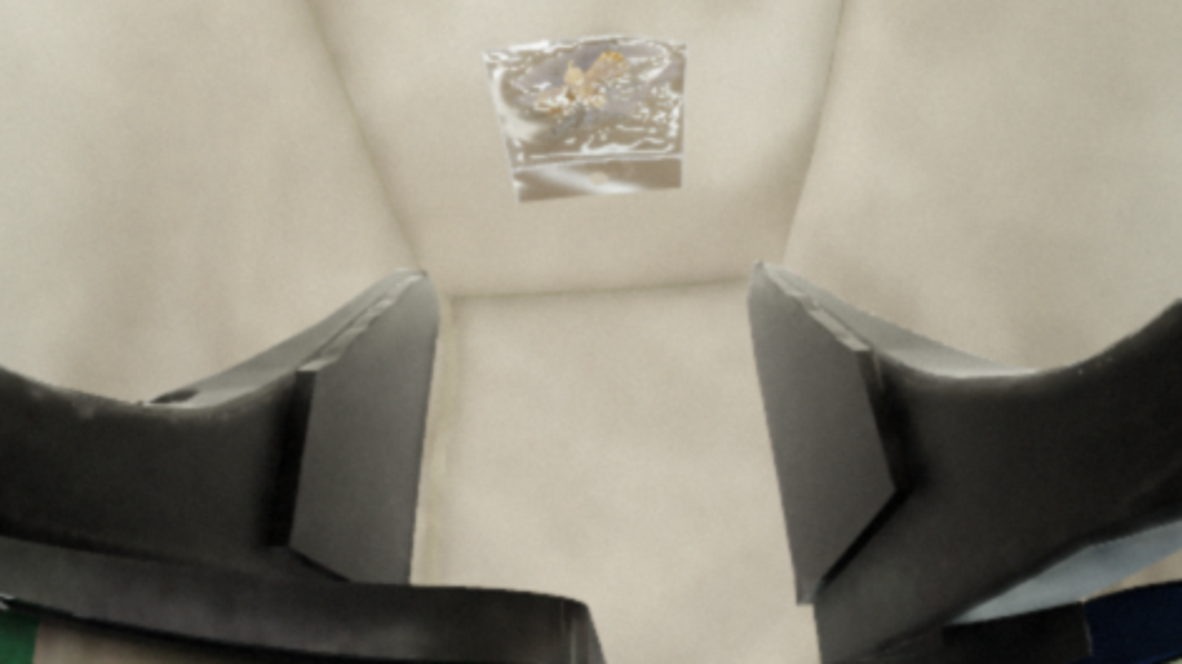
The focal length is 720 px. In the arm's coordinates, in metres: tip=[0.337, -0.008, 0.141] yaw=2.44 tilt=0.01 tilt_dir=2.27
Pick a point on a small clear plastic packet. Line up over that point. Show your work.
Small clear plastic packet: pixel (567, 98)
Where the gripper would land: (585, 18)
Offset right in the image ≈ -0.006 m
Offset up in the image ≈ -0.019 m
Image right, in the arm's axes = (cos(yaw), sin(yaw)) = (cos(2.44), sin(2.44)) = (-0.764, 0.645)
Image up, in the arm's axes = (-sin(yaw), cos(yaw)) = (-0.645, -0.764)
Move = offset right × image right + offset up × image up = -0.006 × (-0.764, 0.645) + (-0.019) × (-0.645, -0.764) = (0.017, 0.011) m
Goal = tip + move = (0.337, -0.008) + (0.017, 0.011) = (0.354, 0.003) m
Length of the move = √(0.017² + 0.011²) = 0.02025 m
Lined up already (within 0.02 m)? 0.02025 ≥ 0.02, so no
